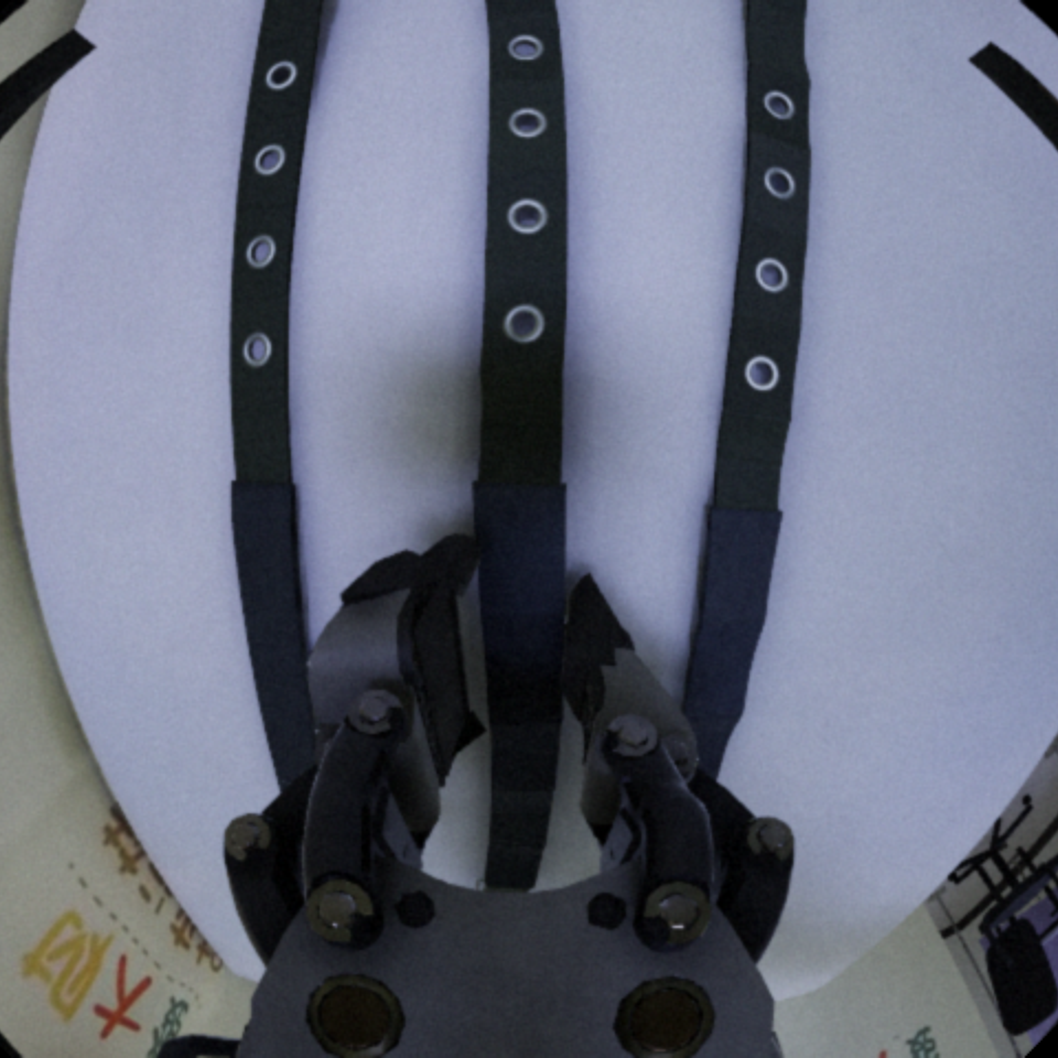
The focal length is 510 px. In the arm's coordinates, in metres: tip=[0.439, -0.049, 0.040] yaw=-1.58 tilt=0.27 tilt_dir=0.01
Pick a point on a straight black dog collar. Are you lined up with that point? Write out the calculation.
Straight black dog collar: pixel (276, 115)
Going straight down, the gripper lands at: (521, 582)
Offset right in the picture ≈ -0.066 m
Offset up in the picture ≈ 0.136 m
Picture right, in the arm's axes = (cos(yaw), sin(yaw)) = (cos(-1.58), sin(-1.58)) = (-0.009, -1.000)
Picture up, in the arm's axes = (-sin(yaw), cos(yaw)) = (1.000, -0.009)
Move = offset right × picture right + offset up × picture up = -0.066 × (-0.009, -1.000) + 0.136 × (1.000, -0.009) = (0.137, 0.065) m
Target = tip + move = (0.439, -0.049) + (0.137, 0.065) = (0.576, 0.016) m
Distance to move = √(0.137² + 0.065²) = 0.152 m
Lined up (within 0.02 m)? 0.152 ≥ 0.02, so no
